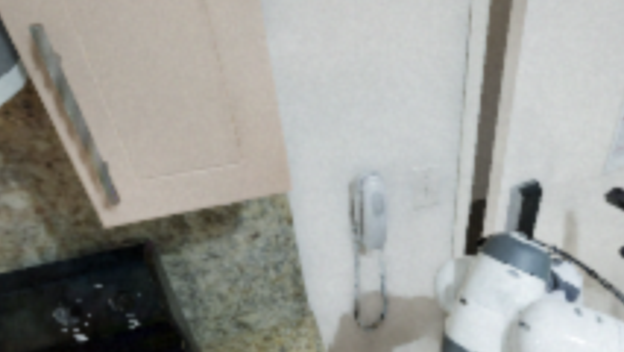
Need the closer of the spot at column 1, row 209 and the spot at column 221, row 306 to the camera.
the spot at column 1, row 209
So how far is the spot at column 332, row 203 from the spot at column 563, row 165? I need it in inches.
22.4 inches
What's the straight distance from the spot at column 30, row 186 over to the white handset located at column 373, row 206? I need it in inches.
23.9 inches
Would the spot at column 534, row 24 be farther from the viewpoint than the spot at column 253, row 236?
no
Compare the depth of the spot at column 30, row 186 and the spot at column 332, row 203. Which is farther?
the spot at column 332, row 203
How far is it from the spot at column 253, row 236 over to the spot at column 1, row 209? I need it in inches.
16.7 inches
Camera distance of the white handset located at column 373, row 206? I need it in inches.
41.4 inches
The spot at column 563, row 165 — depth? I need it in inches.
43.9 inches
